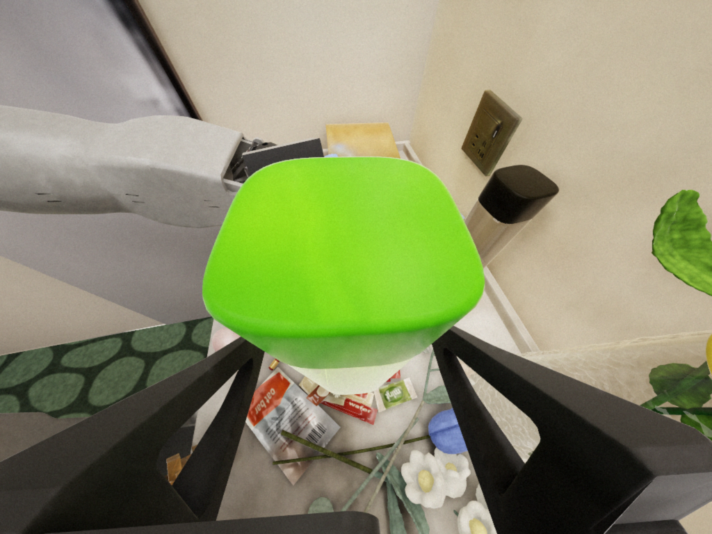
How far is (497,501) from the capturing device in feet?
0.23

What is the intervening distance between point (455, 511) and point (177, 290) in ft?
3.93

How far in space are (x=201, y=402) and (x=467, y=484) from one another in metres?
0.33

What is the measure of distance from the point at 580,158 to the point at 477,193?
6.34 inches

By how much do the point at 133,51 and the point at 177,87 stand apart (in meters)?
0.07

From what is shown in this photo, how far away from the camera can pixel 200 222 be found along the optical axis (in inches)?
9.96

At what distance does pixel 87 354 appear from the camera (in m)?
1.13

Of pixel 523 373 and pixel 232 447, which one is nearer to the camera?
pixel 523 373

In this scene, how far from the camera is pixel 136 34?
36.1 centimetres

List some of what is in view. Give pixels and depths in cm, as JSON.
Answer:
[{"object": "bell flower stem", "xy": [440, 393], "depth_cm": 26.8}, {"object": "green candy packet", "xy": [388, 398], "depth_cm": 28.5}, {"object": "wall socket", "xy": [491, 116], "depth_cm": 32.3}]

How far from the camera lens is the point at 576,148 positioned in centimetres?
23.4

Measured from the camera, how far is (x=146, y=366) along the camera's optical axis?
3.632 feet

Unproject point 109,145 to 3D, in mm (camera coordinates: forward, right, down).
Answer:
(197, -228, -112)

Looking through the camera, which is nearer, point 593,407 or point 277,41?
point 593,407

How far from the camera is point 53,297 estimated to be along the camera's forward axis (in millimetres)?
857

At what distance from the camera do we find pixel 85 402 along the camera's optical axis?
1018mm

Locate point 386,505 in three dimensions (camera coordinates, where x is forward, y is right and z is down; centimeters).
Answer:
(23.6, 3.4, 26.5)
